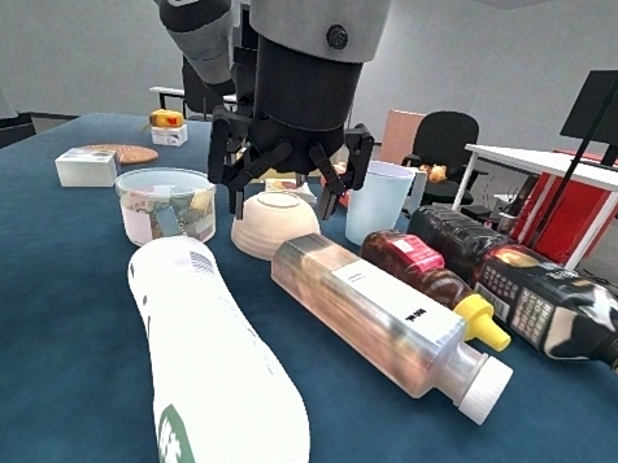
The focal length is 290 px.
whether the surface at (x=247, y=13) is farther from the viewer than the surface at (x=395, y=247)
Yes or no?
No

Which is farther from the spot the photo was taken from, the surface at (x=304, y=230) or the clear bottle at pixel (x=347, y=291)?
The surface at (x=304, y=230), it's more distant.

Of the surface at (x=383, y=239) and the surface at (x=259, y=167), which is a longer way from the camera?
It would be the surface at (x=383, y=239).

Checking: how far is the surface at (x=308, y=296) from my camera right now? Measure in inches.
It's about 9.5 inches away.

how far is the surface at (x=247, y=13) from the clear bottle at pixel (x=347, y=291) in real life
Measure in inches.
Close to 9.0 inches.

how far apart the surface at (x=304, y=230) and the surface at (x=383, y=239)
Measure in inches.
The distance is about 3.6 inches.

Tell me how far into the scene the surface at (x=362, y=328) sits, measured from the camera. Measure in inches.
Its depth is about 7.9 inches.

